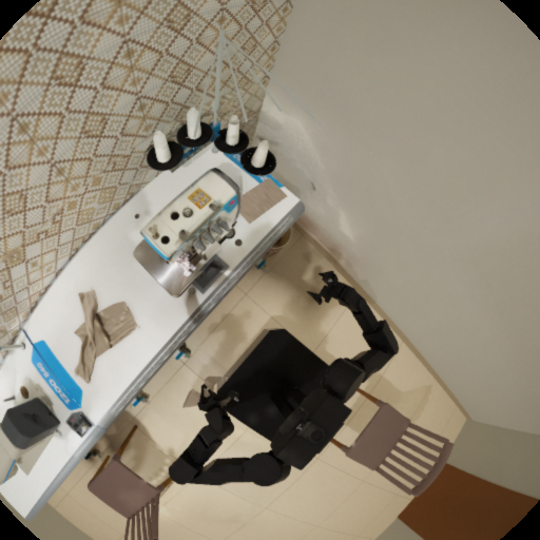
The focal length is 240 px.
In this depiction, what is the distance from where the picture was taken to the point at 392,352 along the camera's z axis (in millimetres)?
921

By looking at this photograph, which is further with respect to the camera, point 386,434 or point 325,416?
point 386,434

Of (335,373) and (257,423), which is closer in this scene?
(335,373)

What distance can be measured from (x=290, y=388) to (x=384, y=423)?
66.9 cm

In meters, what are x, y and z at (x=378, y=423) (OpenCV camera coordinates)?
(0.651, 0.925, 1.171)

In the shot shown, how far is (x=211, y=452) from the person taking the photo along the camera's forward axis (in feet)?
2.151

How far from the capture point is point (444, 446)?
2.919 ft

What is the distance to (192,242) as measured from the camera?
25.96 inches

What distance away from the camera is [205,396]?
0.788 meters

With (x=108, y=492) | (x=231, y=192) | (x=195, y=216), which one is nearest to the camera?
(x=195, y=216)

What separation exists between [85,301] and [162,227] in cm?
46.3

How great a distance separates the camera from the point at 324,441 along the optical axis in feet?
2.042

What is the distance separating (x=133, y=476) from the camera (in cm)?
84.1

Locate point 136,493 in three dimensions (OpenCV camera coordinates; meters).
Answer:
(-0.749, 1.252, 0.811)

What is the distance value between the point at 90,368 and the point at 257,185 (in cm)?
96.6

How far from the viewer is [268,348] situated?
4.477 ft

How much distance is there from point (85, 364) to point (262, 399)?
0.976m
